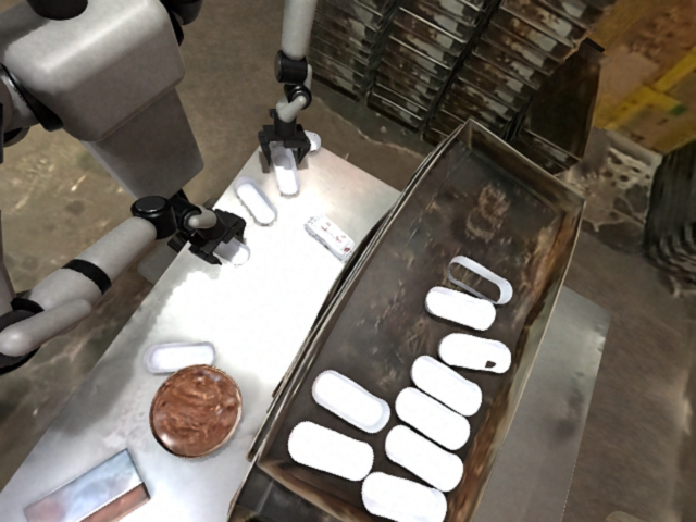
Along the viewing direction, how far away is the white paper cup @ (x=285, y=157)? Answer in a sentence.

The camera is 99.0 centimetres from the white paper cup @ (x=285, y=157).

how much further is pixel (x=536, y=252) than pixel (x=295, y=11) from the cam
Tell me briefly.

15.9 centimetres.

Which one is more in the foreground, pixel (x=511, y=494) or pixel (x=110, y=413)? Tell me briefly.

Going with pixel (x=110, y=413).

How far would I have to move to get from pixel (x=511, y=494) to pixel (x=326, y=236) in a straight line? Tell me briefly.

About 80.7 centimetres apart.

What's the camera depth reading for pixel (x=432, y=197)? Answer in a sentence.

It's roughly 77.9 centimetres from the lens.

